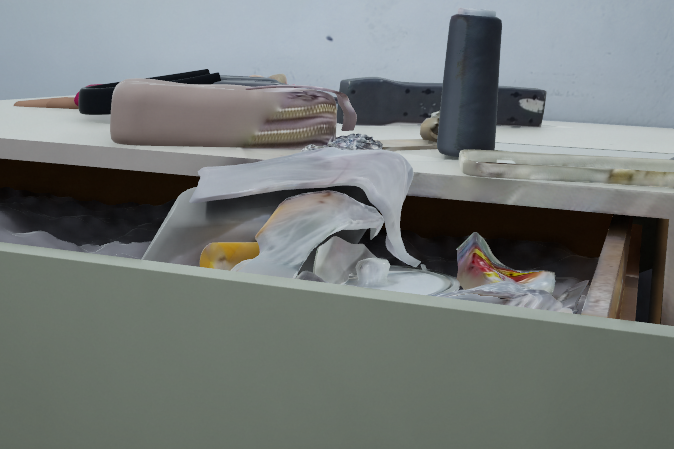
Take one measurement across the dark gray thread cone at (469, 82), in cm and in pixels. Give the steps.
Actual size ≈ 4.2 cm
Endpoints: (443, 81), (498, 84)
Size in pixels = √((498 - 443)² + (84 - 81)²) = 55 px
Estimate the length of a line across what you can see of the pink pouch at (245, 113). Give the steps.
Actual size ≈ 20.6 cm
Endpoints: (111, 111), (356, 116)
Size in pixels = √((356 - 111)² + (116 - 111)²) = 245 px
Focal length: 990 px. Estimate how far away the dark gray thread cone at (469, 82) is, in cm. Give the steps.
Depth = focal length × actual size / size in pixels = 990 × 4.2 / 55 = 75.6 cm
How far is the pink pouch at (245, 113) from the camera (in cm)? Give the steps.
Depth = focal length × actual size / size in pixels = 990 × 20.6 / 245 = 83.2 cm
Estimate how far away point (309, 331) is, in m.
0.41
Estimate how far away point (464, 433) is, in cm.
39.6
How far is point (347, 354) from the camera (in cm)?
41.0
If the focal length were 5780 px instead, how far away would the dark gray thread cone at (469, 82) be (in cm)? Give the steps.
Depth = focal length × actual size / size in pixels = 5780 × 4.2 / 55 = 441.4 cm
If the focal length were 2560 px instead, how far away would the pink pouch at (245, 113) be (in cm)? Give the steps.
Depth = focal length × actual size / size in pixels = 2560 × 20.6 / 245 = 215.2 cm
